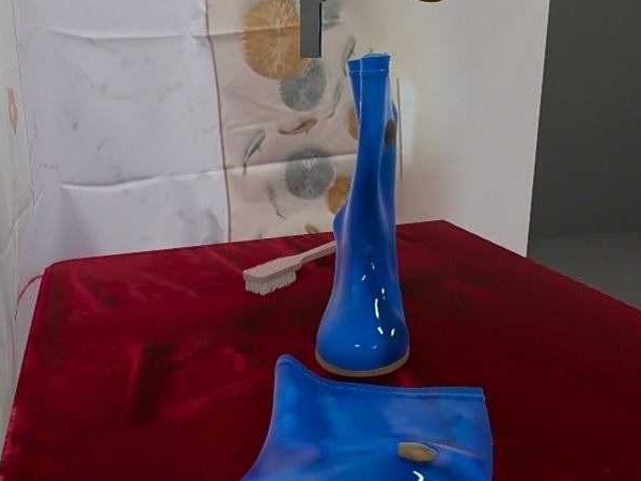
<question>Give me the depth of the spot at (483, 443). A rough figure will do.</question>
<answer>17 inches</answer>
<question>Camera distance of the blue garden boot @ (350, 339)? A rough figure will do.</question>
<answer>21 inches</answer>
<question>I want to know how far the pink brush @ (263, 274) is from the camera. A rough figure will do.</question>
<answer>29 inches</answer>
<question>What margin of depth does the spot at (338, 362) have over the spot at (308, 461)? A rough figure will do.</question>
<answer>7 inches</answer>
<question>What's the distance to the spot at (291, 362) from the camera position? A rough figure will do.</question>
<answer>20 inches</answer>
